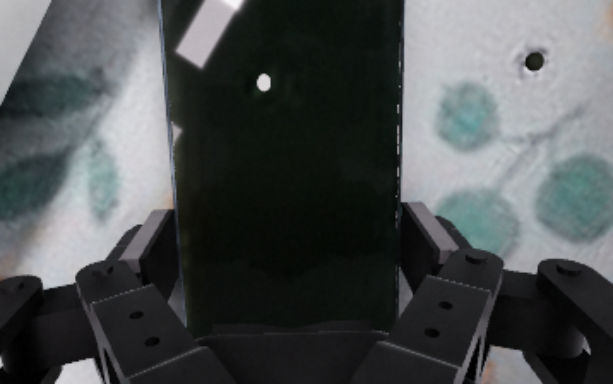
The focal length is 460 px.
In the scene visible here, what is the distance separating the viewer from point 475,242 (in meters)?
0.160

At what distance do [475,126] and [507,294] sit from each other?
6.5cm

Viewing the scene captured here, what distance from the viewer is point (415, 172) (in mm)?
154

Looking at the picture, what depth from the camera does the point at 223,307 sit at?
0.151 metres

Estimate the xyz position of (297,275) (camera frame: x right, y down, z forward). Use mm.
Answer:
(-3, 27, 150)

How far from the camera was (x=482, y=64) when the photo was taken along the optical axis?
0.486ft

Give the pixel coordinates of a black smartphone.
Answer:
(331,71)

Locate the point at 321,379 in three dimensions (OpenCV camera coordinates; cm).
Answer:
(0.2, 3.0, 7.4)

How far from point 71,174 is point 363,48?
0.102m

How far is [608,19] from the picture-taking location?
14.8 cm

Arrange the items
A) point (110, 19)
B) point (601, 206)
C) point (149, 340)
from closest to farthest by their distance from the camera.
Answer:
point (149, 340) → point (110, 19) → point (601, 206)

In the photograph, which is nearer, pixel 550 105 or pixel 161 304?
pixel 161 304

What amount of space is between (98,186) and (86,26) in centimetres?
5.0

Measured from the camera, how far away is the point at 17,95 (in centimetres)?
14.1

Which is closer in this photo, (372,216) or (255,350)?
(255,350)

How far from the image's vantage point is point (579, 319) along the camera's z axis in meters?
0.091

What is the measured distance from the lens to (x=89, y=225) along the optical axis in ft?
0.495

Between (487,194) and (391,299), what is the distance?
4.8cm
